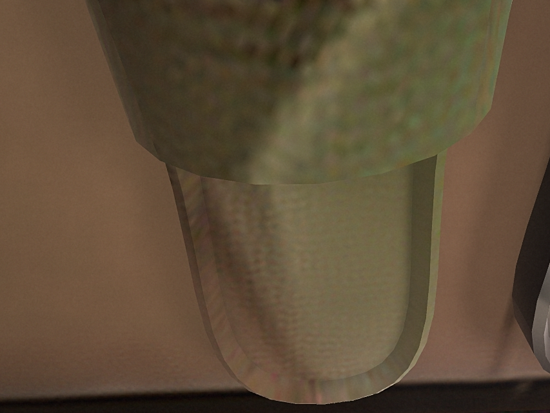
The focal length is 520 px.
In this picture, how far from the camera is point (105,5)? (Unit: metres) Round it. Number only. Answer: 0.09
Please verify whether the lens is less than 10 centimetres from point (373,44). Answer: yes
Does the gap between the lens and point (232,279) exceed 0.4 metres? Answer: no
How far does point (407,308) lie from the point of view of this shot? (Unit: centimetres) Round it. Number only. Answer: 17
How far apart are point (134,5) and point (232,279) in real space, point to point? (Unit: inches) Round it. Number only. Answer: 4
